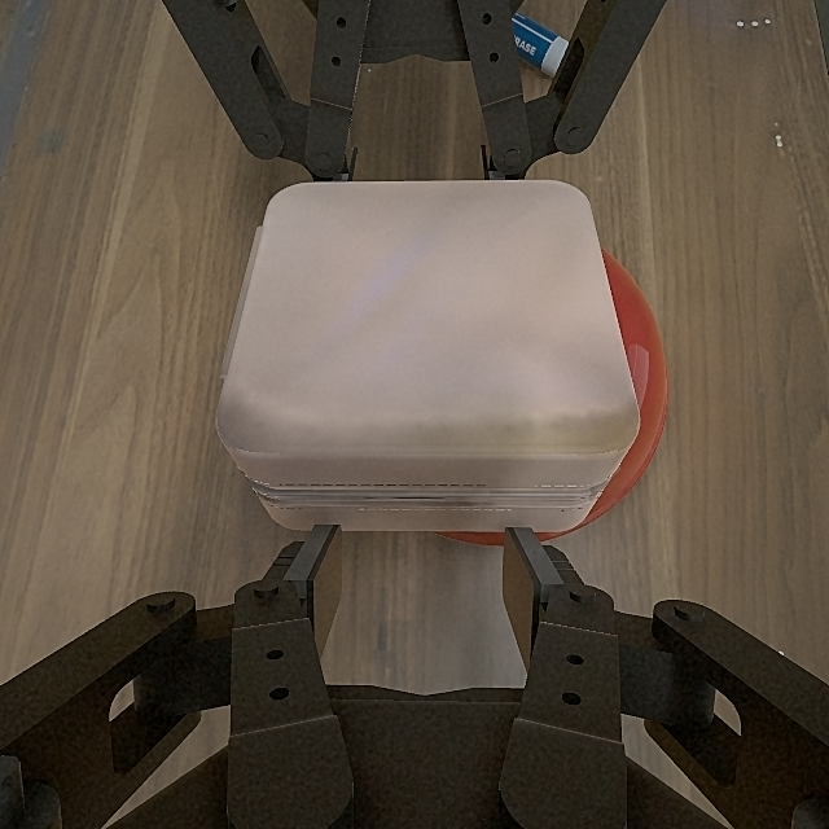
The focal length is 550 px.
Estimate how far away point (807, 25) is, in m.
0.33
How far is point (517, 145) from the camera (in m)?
0.17
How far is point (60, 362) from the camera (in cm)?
27.2
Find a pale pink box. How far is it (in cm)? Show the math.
Pixel: (464, 365)
Endpoints: (224, 356), (625, 356)
Size in pixels = 625 - 224 = 401 px
Actual size ≈ 9.8 cm
Distance = focal length · actual size / size in pixels = 550 · 9.8 / 401 = 13.4 cm
